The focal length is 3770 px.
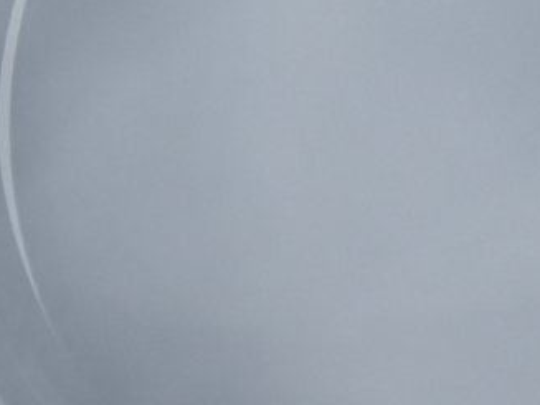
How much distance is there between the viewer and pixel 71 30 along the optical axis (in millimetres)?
331

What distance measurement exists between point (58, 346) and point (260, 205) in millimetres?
21

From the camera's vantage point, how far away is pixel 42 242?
1.068 ft

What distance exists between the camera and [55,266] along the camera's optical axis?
0.33 m

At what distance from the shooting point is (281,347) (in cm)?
32.3

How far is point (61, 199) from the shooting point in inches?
12.85

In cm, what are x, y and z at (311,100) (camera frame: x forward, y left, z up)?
(32.8, -0.4, 0.9)

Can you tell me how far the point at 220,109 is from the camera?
1.077ft

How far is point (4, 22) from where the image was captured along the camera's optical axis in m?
0.33

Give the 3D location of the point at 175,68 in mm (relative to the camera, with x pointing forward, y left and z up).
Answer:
(329, 8, 12)

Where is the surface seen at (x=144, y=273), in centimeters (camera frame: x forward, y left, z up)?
(32.4, 1.1, -0.6)

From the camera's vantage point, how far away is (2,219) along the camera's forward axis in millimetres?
325

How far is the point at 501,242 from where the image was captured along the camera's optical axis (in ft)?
1.06
